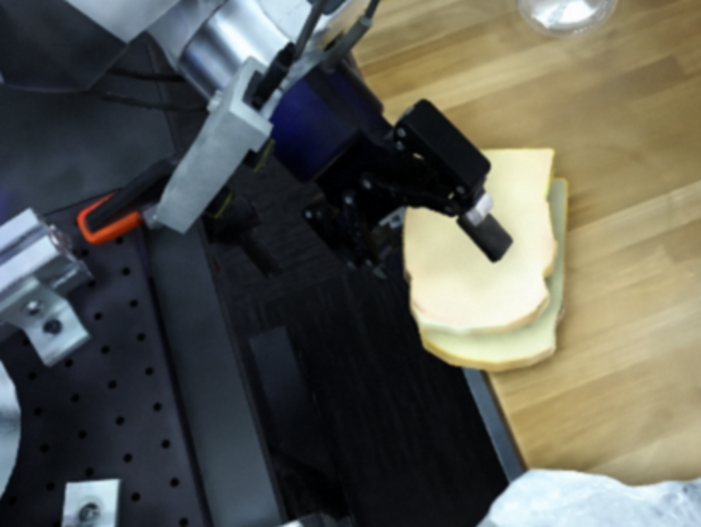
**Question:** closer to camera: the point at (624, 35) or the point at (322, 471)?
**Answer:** the point at (624, 35)

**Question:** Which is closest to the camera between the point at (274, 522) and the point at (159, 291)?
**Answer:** the point at (274, 522)

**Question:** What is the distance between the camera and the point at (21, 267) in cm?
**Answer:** 47.2 centimetres

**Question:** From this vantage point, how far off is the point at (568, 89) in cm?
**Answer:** 56.0 centimetres

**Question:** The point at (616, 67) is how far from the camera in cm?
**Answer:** 56.1 centimetres

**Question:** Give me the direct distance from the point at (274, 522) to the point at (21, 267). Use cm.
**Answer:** 22.7 centimetres

